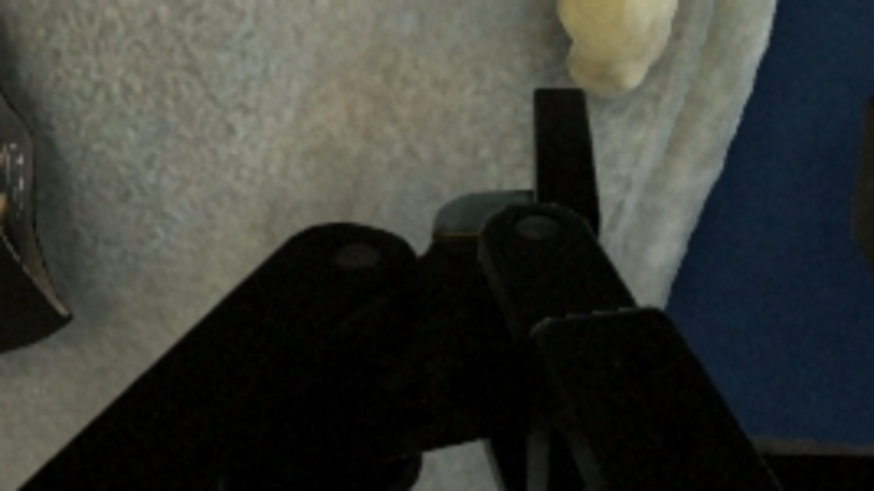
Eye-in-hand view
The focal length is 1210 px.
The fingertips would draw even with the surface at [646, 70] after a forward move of thirty-five millimetres.
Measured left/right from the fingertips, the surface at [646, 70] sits seven millimetres to the left.
